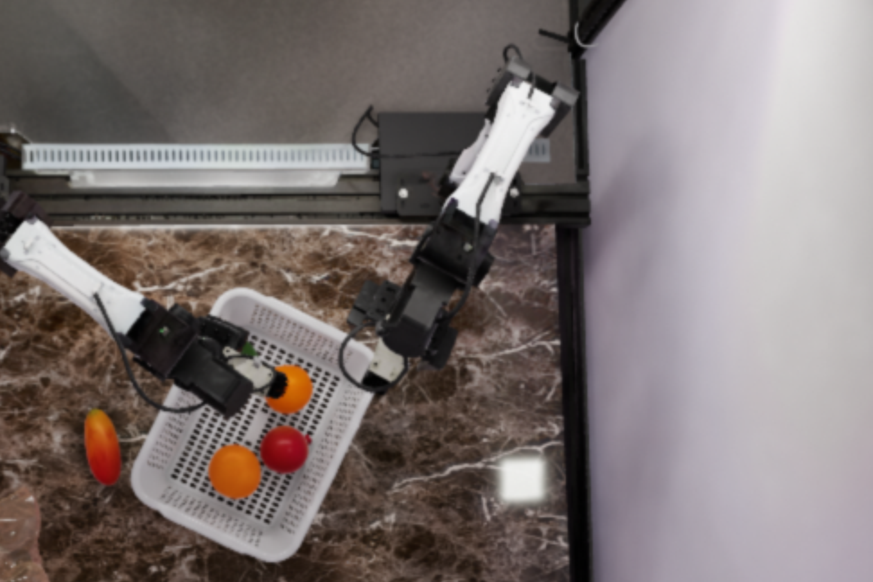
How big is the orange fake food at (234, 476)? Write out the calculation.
Real size ≈ 8.3 cm
Endpoints: (234, 443), (234, 499)
Size in pixels = 499 - 443 = 56 px
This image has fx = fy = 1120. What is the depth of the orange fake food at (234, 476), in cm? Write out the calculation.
Distance = focal length * real size / size in pixels = 1120 * 8.3 / 56 = 166.0 cm
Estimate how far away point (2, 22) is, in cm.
174.0
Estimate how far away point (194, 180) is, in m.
1.75
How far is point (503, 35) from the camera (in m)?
1.81
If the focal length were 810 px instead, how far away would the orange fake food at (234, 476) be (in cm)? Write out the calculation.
Distance = focal length * real size / size in pixels = 810 * 8.3 / 56 = 120.1 cm
